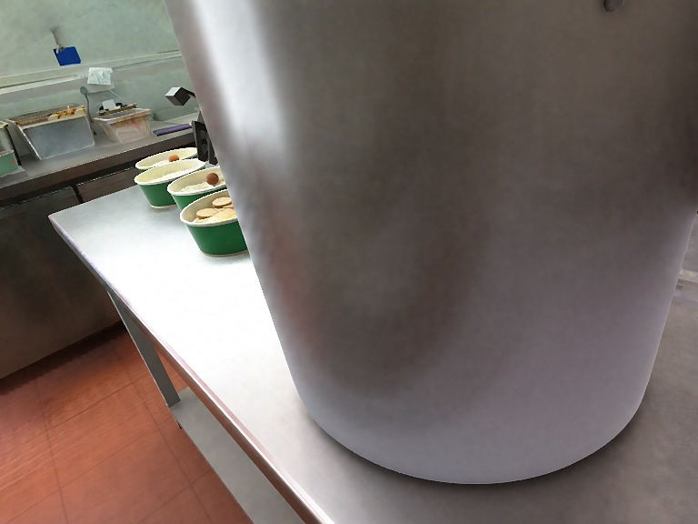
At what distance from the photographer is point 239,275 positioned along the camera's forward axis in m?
0.63

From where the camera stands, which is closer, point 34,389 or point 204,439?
point 204,439

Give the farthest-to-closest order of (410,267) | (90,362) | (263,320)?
(90,362) → (263,320) → (410,267)

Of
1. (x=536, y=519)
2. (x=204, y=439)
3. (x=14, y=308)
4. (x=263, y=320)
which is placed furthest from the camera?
(x=14, y=308)

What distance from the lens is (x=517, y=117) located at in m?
0.17

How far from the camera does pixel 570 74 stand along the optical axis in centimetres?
16.4

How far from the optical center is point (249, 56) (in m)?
0.19

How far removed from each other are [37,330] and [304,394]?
179.6 centimetres

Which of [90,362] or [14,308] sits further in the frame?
[90,362]

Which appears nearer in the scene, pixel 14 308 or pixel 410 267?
pixel 410 267

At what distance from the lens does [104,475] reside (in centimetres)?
128.0

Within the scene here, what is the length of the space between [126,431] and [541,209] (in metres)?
1.59

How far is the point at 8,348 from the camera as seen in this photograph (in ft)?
5.38

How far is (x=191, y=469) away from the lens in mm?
1246

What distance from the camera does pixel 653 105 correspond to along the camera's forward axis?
179mm

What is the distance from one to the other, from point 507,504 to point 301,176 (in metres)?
0.25

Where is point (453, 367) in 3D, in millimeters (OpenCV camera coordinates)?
(59, 59, 241)

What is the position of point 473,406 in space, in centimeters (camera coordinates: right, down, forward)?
(7.4, 8.6, 25.5)

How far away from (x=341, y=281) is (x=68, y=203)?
1.77 m

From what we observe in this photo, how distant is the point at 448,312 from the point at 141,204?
992 mm

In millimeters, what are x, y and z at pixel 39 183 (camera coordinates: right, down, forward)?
(-1116, -284, 1542)

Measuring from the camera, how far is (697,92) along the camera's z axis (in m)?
0.19

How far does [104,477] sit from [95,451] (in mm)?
127
